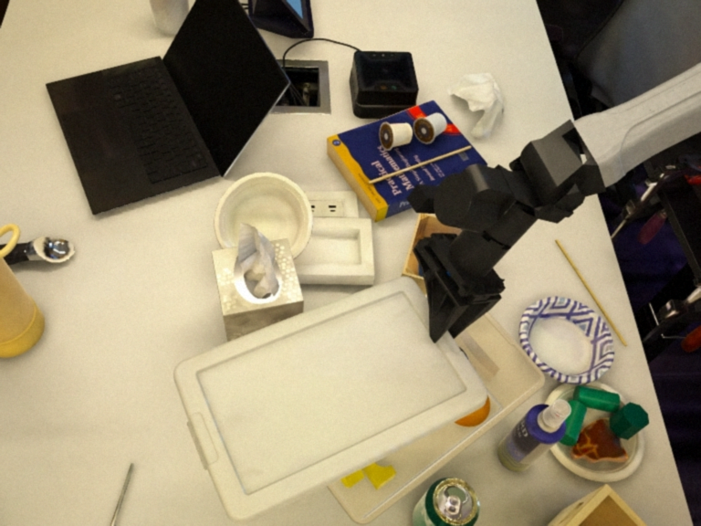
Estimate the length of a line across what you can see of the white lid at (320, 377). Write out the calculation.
Physical size ≈ 20.4 cm
Opposite edges: (291, 316), (363, 467)
Size in the image = √((363 − 291)² + (467 − 316)²) = 167 px
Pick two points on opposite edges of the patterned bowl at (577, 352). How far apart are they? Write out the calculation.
Physical size ≈ 14.8 cm
Opposite edges: (531, 304), (602, 375)
Size in the image = √((602 − 531)² + (375 − 304)²) = 100 px
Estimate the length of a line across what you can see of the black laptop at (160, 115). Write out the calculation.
Physical size ≈ 40.3 cm
Opposite edges: (74, 164), (272, 53)
Size in the image = √((272 − 74)² + (164 − 53)²) = 227 px
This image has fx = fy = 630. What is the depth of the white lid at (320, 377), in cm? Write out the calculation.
Distance = focal length × physical size ÷ size in the image = 630 × 20.4 ÷ 167 = 77.0 cm
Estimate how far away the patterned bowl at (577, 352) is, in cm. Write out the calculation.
Distance = focal length × physical size ÷ size in the image = 630 × 14.8 ÷ 100 = 93.2 cm
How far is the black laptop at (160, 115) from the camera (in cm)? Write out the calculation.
Distance = focal length × physical size ÷ size in the image = 630 × 40.3 ÷ 227 = 111.8 cm
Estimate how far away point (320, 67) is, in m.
1.325
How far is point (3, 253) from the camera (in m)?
0.715
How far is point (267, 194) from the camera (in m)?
1.050
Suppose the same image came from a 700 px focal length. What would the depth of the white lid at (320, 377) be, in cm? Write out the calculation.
Distance = focal length × physical size ÷ size in the image = 700 × 20.4 ÷ 167 = 85.5 cm
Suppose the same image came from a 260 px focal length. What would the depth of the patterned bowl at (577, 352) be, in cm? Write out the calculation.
Distance = focal length × physical size ÷ size in the image = 260 × 14.8 ÷ 100 = 38.5 cm
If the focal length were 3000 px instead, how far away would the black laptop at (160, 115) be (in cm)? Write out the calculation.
Distance = focal length × physical size ÷ size in the image = 3000 × 40.3 ÷ 227 = 532.6 cm
